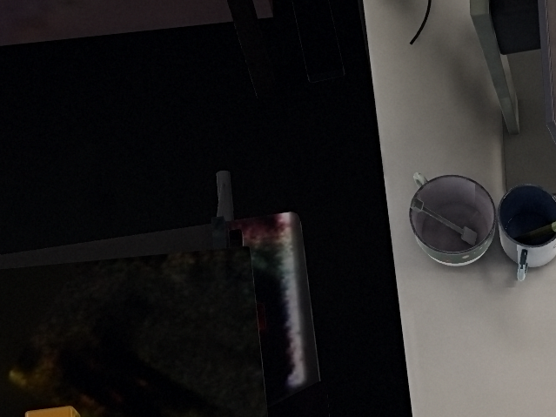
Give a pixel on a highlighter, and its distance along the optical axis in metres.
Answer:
(550, 227), 2.274 metres

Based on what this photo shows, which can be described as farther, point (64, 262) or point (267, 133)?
point (267, 133)

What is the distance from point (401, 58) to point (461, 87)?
0.377ft

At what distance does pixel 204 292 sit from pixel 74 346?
22.0 cm

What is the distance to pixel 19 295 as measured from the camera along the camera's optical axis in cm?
243.2

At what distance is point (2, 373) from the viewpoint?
238.3 centimetres

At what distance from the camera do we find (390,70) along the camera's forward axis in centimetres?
253.3

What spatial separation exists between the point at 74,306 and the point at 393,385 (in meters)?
0.984

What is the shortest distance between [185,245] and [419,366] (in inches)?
18.40

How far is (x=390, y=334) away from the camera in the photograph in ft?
10.603

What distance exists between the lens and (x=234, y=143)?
3.470 meters

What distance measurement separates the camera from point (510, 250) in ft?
7.641

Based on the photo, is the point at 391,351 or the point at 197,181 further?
the point at 197,181

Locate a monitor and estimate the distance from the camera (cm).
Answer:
(544, 63), 196.1 cm

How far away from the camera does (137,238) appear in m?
2.558

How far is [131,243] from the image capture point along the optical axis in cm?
255.6

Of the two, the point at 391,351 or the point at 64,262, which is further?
the point at 391,351

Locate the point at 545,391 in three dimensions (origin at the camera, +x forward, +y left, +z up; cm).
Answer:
(227.5, -40.1, -27.4)

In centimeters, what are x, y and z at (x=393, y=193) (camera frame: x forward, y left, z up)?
(244.1, -18.6, 2.4)
